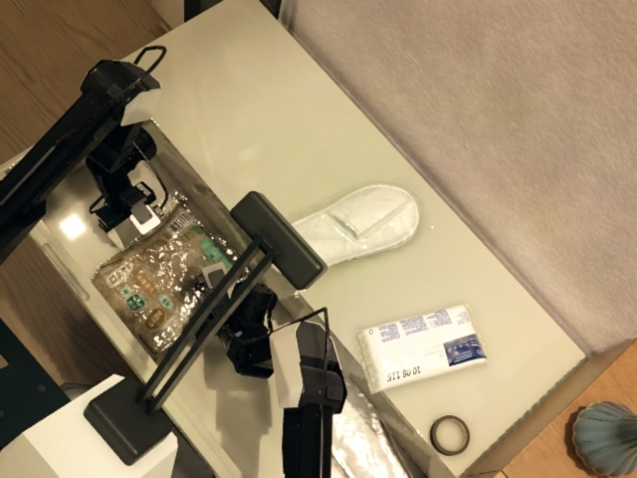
Prompt: distance camera the white slipper at pixel (365, 232)
Response: 4.1 ft.

Prompt: distance camera the black tape roll at pixel (464, 429)
Response: 3.8 ft.

Prompt: distance camera the spot at (395, 105)
Response: 4.3 ft.

Prompt: distance camera the spot at (221, 19)
Response: 4.6 ft.

